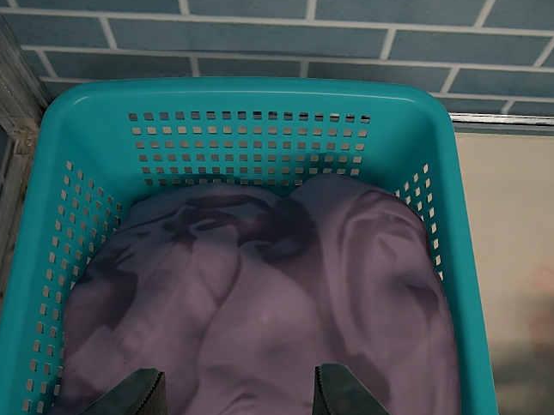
So how much further back is pixel x=0, y=141 than pixel x=488, y=382, then (cm)? roughly 20.5cm
How far away from the viewer does pixel x=264, y=205 sit (cm)? roughly 38.5cm
which one is more distant pixel x=59, y=326 or pixel x=365, y=172 pixel x=365, y=172
What is the distance between the turquoise plastic basket near x=414, y=142 and pixel x=59, y=326, measured point to point (cm)? roughly 25.5cm
What distance separates the turquoise plastic basket near x=414, y=142 from the camera (cm)? roughly 37.1cm
